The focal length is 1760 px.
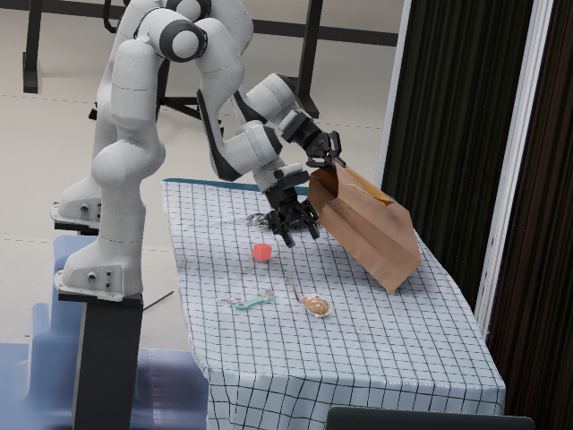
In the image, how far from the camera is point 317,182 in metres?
4.956

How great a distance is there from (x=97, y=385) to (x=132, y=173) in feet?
1.894

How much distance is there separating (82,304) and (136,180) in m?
0.429

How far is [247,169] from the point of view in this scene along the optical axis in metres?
4.428

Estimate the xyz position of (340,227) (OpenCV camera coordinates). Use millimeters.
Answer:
(142, 34, 4614)

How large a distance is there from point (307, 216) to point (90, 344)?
25.27 inches

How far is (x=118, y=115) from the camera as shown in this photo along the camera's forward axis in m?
4.228

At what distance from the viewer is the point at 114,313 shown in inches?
172.02

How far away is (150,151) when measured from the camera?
4300 mm

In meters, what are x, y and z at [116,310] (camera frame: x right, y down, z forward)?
(-0.421, 0.236, 4.367)

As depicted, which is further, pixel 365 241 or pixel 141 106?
pixel 365 241

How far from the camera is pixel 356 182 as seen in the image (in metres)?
4.824

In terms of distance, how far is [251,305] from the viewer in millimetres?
4436

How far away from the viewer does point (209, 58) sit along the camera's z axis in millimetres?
4265

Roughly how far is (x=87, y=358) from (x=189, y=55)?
0.815m

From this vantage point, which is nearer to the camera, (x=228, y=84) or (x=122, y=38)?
(x=228, y=84)
